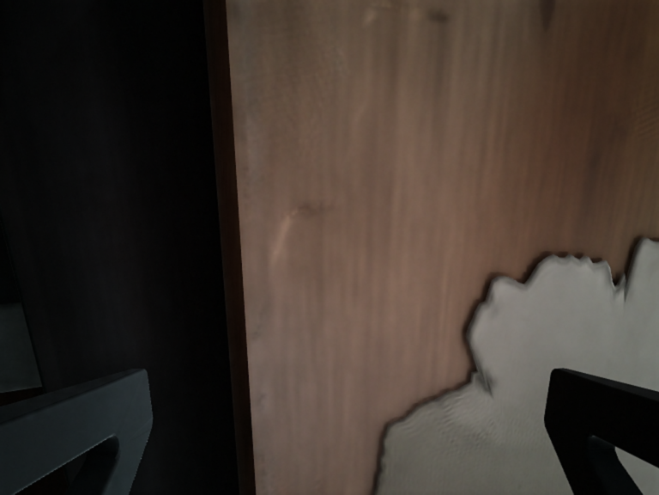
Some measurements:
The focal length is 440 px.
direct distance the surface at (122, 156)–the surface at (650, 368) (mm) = 184
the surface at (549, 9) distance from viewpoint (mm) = 105
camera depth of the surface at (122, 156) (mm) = 99
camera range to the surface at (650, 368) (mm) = 156
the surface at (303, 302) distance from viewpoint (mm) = 101
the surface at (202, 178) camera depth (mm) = 106
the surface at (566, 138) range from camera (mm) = 117
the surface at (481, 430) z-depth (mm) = 132
